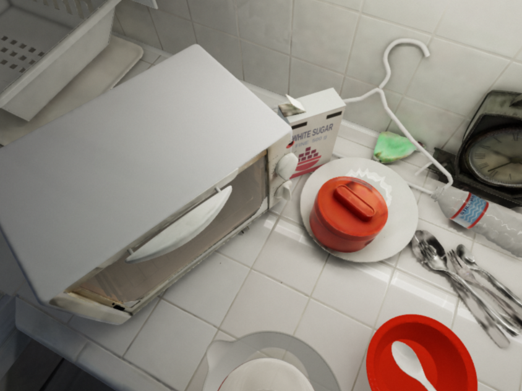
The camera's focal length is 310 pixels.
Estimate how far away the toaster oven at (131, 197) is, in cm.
35.6
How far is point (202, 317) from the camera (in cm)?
50.9
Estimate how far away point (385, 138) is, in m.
0.62
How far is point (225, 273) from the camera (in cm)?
53.8
